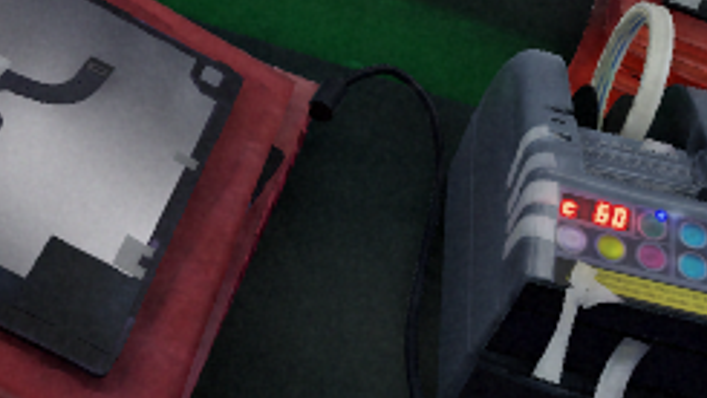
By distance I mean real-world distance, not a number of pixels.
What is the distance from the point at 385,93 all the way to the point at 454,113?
4.9 centimetres

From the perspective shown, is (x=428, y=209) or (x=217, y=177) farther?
(x=428, y=209)

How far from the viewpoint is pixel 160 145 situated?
20.08 inches

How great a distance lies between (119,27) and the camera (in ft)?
1.827

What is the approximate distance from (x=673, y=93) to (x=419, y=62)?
22.7 cm

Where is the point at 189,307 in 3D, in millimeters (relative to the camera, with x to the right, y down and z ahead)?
(-74, 49, 459)

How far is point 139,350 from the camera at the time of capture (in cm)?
43.2

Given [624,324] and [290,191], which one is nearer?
[624,324]

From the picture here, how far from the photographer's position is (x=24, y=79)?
491mm

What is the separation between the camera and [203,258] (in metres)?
0.483

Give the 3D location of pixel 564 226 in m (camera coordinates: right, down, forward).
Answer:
(0.087, 0.011, 0.443)

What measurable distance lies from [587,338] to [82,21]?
30.5cm

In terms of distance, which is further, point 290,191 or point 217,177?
point 290,191

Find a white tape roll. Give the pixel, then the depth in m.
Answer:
[662,47], 0.507 m

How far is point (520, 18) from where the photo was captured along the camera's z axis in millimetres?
842

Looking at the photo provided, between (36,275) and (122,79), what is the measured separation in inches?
5.77

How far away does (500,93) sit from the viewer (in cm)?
56.4

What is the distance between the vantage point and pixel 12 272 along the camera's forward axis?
16.29 inches
